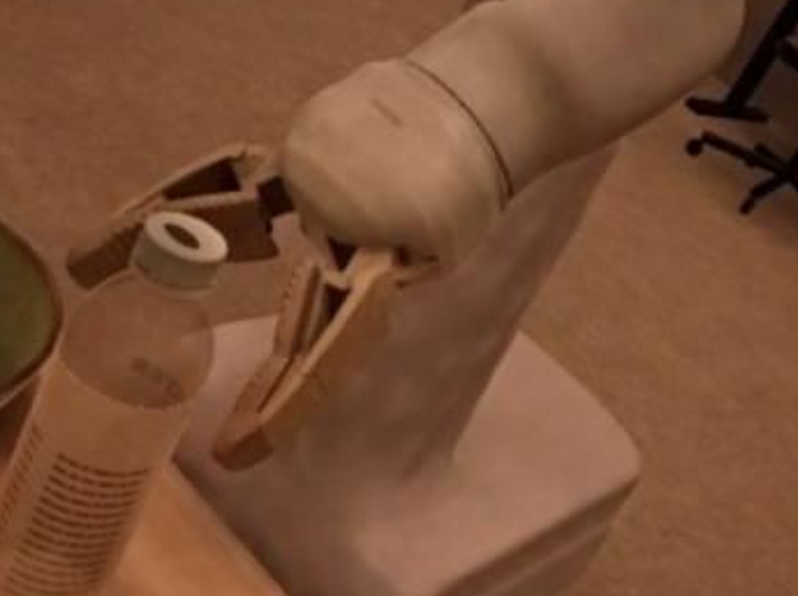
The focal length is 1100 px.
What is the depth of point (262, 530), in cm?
90.9
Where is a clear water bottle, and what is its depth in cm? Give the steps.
Pixel: (17, 576)
Opposite edges: (23, 429), (157, 486)
Span in pixels = sqrt((157 - 23)^2 + (486 - 429)^2) = 146 px
Actual span: about 5.7 cm
Distance = focal length * actual span / span in pixels = 1100 * 5.7 / 146 = 42.9 cm
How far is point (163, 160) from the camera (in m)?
1.843
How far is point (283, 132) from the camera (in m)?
2.172
